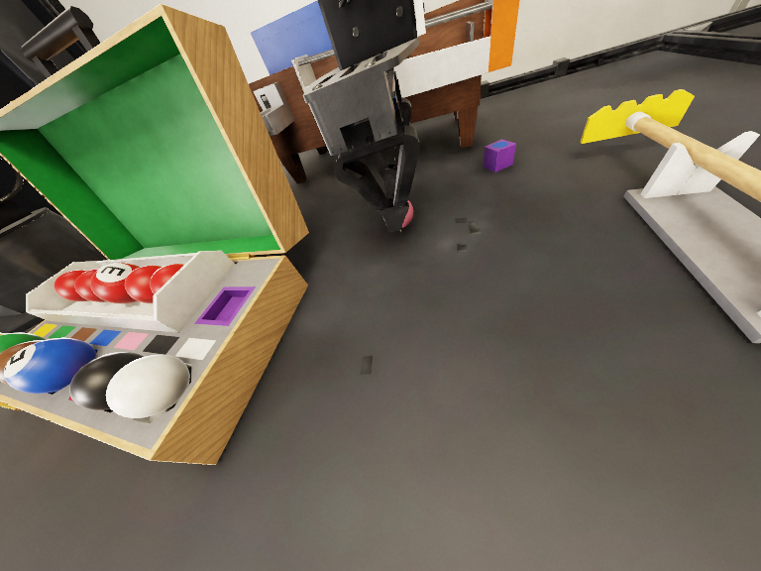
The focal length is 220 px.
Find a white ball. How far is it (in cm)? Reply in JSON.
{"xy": [145, 392], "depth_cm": 10.4}
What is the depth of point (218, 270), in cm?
17.3
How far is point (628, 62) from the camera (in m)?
0.35
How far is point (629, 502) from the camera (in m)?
0.08
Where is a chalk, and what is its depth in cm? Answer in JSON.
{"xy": [498, 150], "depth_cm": 23.1}
